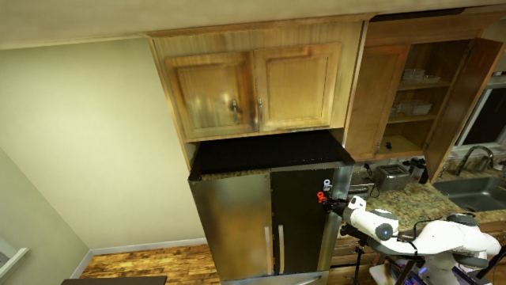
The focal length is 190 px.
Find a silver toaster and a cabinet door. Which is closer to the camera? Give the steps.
Silver toaster: at (393, 174), depth: about 182.5 cm
Cabinet door: at (282, 94), depth: about 98.1 cm
Depths: 98.1 < 182.5
Answer: cabinet door
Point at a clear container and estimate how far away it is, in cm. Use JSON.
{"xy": [421, 108], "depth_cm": 147.7}
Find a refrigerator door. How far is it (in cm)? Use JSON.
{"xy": [301, 223], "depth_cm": 122.2}
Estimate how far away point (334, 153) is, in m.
1.086
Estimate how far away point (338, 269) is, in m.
1.774
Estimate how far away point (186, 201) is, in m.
2.133
